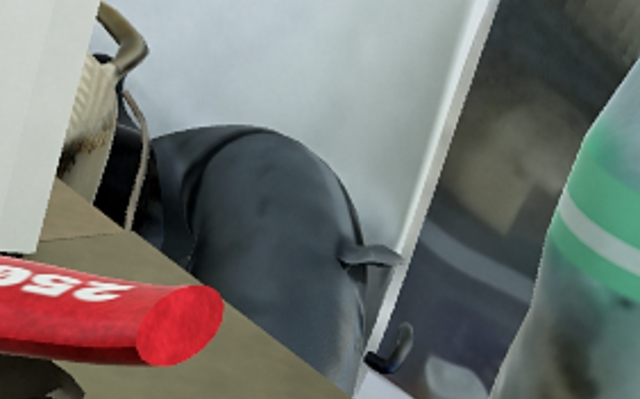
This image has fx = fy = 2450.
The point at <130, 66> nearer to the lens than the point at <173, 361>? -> no
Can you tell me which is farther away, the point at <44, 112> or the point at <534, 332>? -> Of the point at <44, 112> and the point at <534, 332>, the more remote from the camera is the point at <44, 112>.
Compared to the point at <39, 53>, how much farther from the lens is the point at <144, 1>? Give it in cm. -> The point at <144, 1> sits deeper in the scene than the point at <39, 53>, by 76.0 cm.
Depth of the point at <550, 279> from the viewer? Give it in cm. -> The point at <550, 279> lies at roughly 69.1 cm from the camera.
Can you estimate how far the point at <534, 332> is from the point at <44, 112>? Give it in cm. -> The point at <44, 112> and the point at <534, 332> are 22.5 cm apart.
